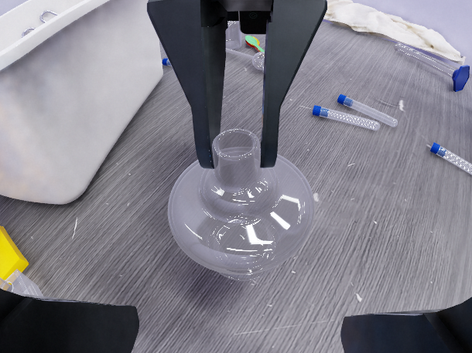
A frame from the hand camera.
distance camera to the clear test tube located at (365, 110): 0.374 m
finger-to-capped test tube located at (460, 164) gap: 0.338 m
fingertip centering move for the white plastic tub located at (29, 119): Left: 0.178 m; up: 0.071 m
